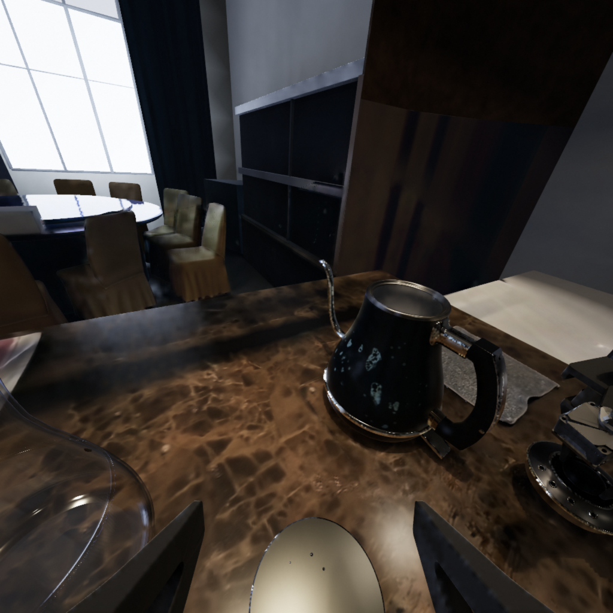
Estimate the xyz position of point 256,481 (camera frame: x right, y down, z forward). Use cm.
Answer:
(-5.2, 18.4, 26.0)

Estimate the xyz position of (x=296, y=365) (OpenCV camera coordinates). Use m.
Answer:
(-0.016, 0.098, 0.412)

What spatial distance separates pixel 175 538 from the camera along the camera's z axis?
0.069m

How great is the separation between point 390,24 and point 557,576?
6.222 ft

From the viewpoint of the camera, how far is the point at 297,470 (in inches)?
10.72

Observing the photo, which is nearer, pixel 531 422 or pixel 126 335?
pixel 531 422

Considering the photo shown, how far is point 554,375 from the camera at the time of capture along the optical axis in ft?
1.429

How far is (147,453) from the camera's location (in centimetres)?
27.6

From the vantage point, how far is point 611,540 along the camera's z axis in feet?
0.782

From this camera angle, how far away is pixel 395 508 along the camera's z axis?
0.248 m

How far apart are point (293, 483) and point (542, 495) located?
24.0 centimetres

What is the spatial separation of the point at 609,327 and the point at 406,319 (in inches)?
47.48

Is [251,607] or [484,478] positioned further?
[484,478]

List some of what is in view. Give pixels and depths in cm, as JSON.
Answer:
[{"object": "black kettle", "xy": [396, 392], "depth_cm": 26.8}]

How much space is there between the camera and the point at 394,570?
210 mm

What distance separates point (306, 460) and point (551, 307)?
125.5cm

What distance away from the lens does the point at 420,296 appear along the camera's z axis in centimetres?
31.3

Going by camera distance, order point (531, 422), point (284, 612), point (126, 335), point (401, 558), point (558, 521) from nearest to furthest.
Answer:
1. point (284, 612)
2. point (401, 558)
3. point (558, 521)
4. point (531, 422)
5. point (126, 335)
